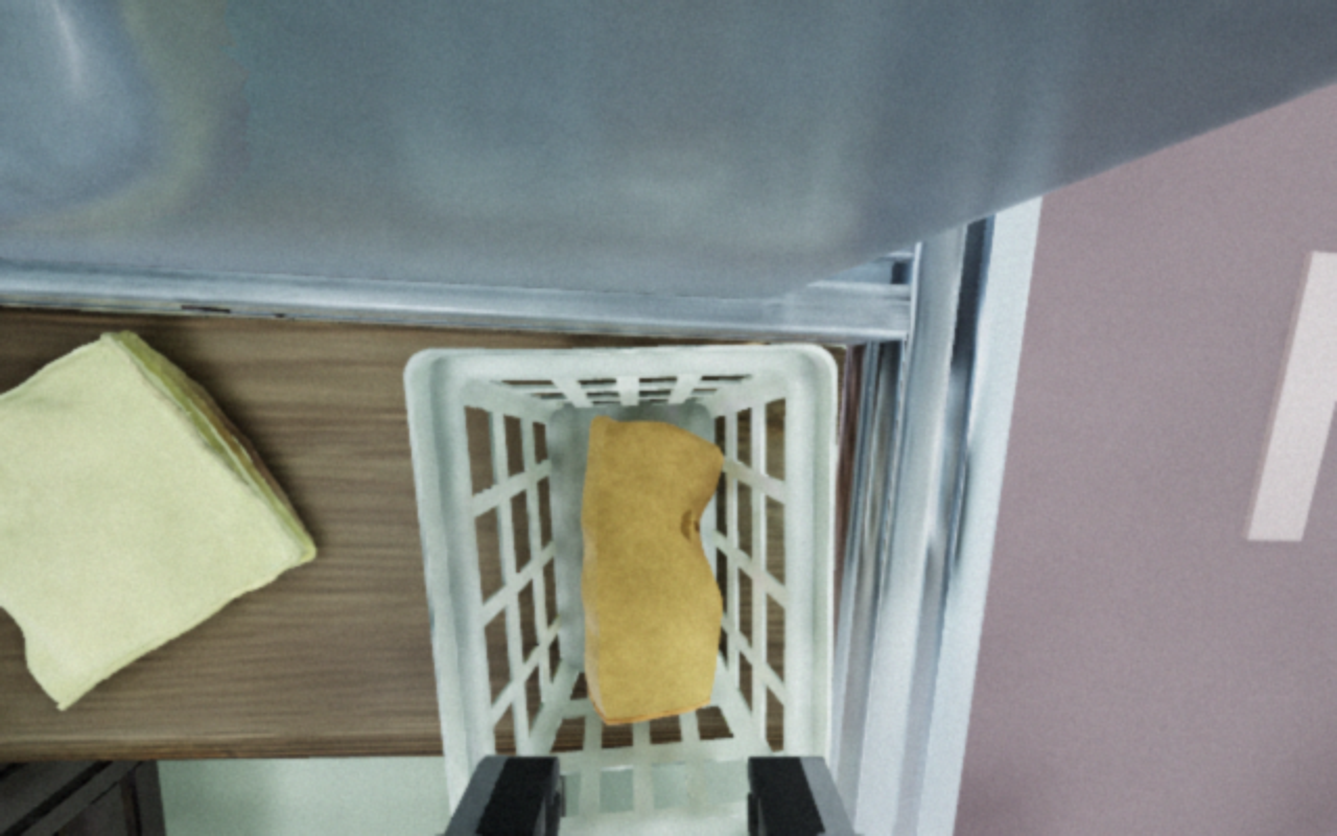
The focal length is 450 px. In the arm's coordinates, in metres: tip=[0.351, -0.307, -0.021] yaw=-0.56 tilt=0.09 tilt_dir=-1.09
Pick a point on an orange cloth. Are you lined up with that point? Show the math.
Orange cloth: at (629, 663)
Spot straight below the gripper: (646, 634)
Offset right in the picture ≈ -0.006 m
Offset up in the picture ≈ -0.008 m
Picture right, in the arm's axes = (cos(yaw), sin(yaw)) = (cos(-0.56), sin(-0.56)) = (0.847, -0.531)
Picture up, in the arm's axes = (-sin(yaw), cos(yaw)) = (0.531, 0.847)
Move = offset right · picture right + offset up · picture up = -0.006 · (0.847, -0.531) + (-0.008) · (0.531, 0.847) = (-0.009, -0.004) m
Target = tip + move = (0.351, -0.307) + (-0.009, -0.004) = (0.342, -0.311) m
Distance to move = √((-0.009)² + (-0.004)²) = 0.010 m
Lined up (within 0.02 m)? 0.010 < 0.02, so yes
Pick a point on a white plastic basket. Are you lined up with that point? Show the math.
White plastic basket: at (809, 471)
Spot straight below the gripper: (646, 634)
Offset right in the picture ≈ 0.044 m
Offset up in the picture ≈ 0.055 m
Picture right, in the arm's axes = (cos(yaw), sin(yaw)) = (cos(-0.56), sin(-0.56)) = (0.847, -0.531)
Picture up, in the arm's axes = (-sin(yaw), cos(yaw)) = (0.531, 0.847)
Move = offset right · picture right + offset up · picture up = 0.044 · (0.847, -0.531) + 0.055 · (0.531, 0.847) = (0.066, 0.023) m
Target = tip + move = (0.351, -0.307) + (0.066, 0.023) = (0.417, -0.284) m
Distance to move = √(0.066² + 0.023²) = 0.070 m
Lined up (within 0.02 m)? 0.070 ≥ 0.02, so no
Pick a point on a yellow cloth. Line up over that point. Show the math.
Yellow cloth: at (84, 506)
Spot straight below the gripper: (646, 634)
Offset right in the picture ≈ -0.189 m
Offset up in the picture ≈ 0.035 m
Picture right, in the arm's axes = (cos(yaw), sin(yaw)) = (cos(-0.56), sin(-0.56)) = (0.847, -0.531)
Picture up, in the arm's axes = (-sin(yaw), cos(yaw)) = (0.531, 0.847)
Move = offset right · picture right + offset up · picture up = -0.189 · (0.847, -0.531) + 0.035 · (0.531, 0.847) = (-0.141, 0.130) m
Target = tip + move = (0.351, -0.307) + (-0.141, 0.130) = (0.210, -0.177) m
Distance to move = √((-0.141)² + 0.130²) = 0.192 m
Lined up before moving (within 0.02 m)? 0.192 ≥ 0.02, so no
